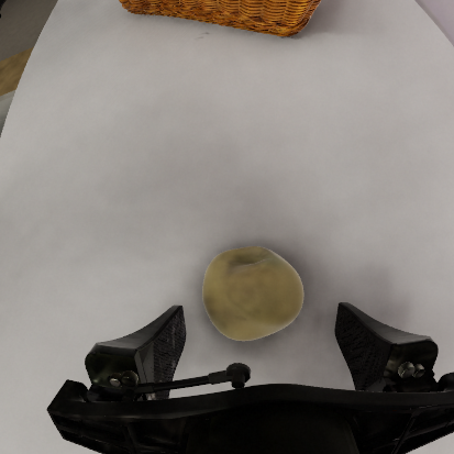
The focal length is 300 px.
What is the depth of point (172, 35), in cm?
29.7
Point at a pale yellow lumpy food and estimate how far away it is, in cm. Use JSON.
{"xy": [259, 287], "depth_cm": 14.9}
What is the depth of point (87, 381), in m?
0.17
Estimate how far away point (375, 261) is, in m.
0.20
